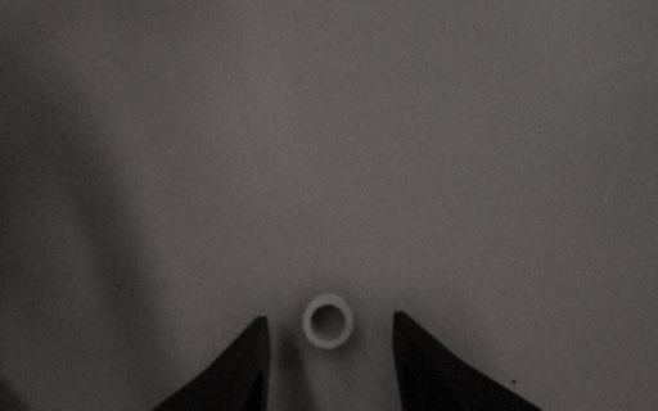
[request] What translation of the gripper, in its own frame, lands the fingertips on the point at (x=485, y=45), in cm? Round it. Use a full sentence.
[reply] Using the gripper's own axes, the move from the fingertips to the point at (x=485, y=45) is 6 centimeters to the right, 8 centimeters up and 7 centimeters forward.
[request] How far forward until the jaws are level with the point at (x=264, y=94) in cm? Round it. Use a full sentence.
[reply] Along the gripper's pointing direction, the point at (x=264, y=94) lies ahead of the fingertips by 6 centimeters.
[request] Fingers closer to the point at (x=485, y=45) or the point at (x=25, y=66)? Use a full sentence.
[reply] Between the point at (x=25, y=66) and the point at (x=485, y=45), the closer to the fingers is the point at (x=485, y=45).
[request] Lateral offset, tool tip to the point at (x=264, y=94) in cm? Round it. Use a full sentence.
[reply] Compared with the fingertips, the point at (x=264, y=94) sits off to the side by 2 centimeters to the left.
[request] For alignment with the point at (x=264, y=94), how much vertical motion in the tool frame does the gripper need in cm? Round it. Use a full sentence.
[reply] According to the wrist camera, the point at (x=264, y=94) sits relative to the claw's center line at 6 centimeters up.
